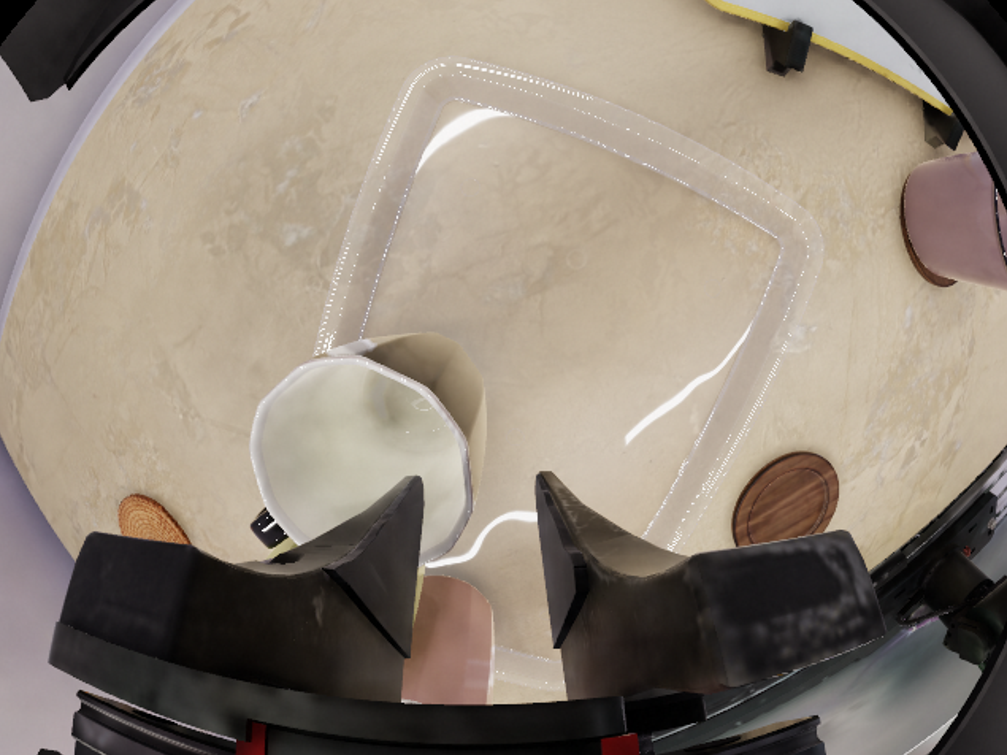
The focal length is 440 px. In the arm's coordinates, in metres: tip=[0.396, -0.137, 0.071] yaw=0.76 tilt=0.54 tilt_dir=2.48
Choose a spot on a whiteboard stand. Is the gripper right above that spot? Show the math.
Whiteboard stand: at (777, 61)
Spot straight below the gripper: (498, 384)
Error right in the image ≈ 0.163 m
Error up in the image ≈ 0.202 m
Image right, in the arm's axes = (cos(yaw), sin(yaw)) = (cos(0.76), sin(0.76)) = (0.725, 0.689)
Image up, in the arm's axes = (-sin(yaw), cos(yaw)) = (-0.689, 0.725)
Move = error right × image right + error up × image up = 0.163 × (0.725, 0.689) + 0.202 × (-0.689, 0.725) = (-0.021, 0.259) m
Goal = tip + move = (0.396, -0.137) + (-0.021, 0.259) = (0.375, 0.122) m
Length of the move = √((-0.021)² + 0.259²) = 0.260 m
Lined up (within 0.02 m)? 0.260 ≥ 0.02, so no
